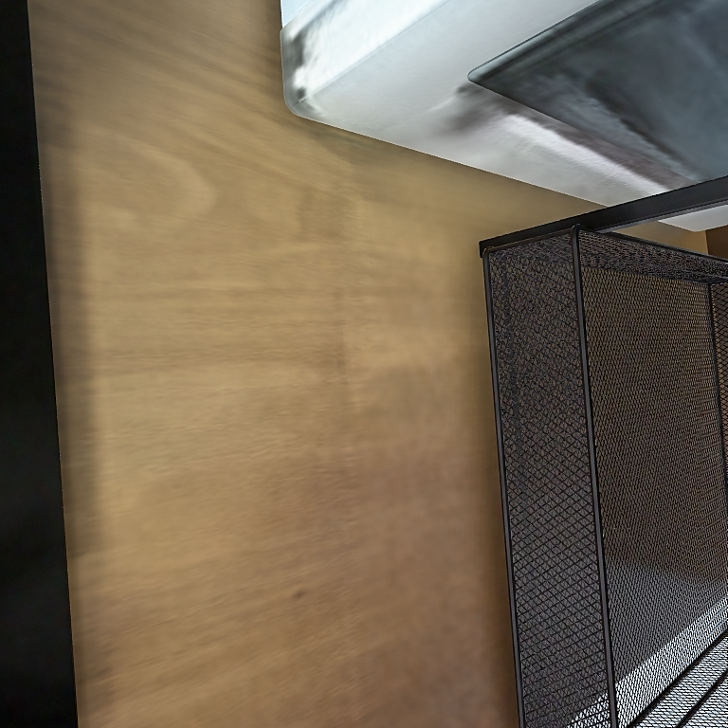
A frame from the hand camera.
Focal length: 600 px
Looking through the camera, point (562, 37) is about 18.6 cm away.
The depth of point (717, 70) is 21.6 cm.
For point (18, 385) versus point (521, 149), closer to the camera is point (18, 385).
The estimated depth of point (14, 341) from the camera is 16.2 cm.
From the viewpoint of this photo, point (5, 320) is 16.1 cm away.
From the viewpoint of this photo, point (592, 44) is 19.1 cm away.
